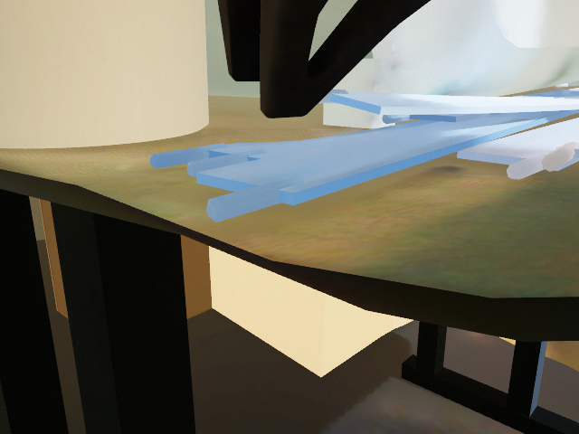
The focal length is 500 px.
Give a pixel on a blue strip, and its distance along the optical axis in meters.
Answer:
(349, 169), 0.113 meters

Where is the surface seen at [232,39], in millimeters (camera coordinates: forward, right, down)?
(129, -15, -46)

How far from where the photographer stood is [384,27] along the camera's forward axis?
0.399 ft

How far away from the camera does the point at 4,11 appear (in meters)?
0.159

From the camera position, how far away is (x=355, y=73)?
0.221 metres

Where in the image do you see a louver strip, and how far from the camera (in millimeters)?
(369, 101), 150 millimeters

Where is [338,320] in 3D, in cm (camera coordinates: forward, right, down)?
(103.8, 10.3, 21.6)

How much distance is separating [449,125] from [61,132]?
5.59 inches

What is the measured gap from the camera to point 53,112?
0.559 feet

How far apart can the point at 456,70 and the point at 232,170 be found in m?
0.156

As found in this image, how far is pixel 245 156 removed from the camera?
144mm

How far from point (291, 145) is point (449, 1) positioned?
104 millimetres

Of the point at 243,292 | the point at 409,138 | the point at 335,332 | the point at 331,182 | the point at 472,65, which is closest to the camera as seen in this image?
the point at 331,182

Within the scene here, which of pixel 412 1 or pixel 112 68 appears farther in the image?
pixel 112 68

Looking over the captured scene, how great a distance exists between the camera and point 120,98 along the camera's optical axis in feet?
0.582

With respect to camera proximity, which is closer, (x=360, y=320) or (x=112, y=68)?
(x=112, y=68)

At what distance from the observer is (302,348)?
42.14 inches

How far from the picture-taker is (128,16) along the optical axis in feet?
0.564

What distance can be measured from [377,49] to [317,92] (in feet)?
0.311
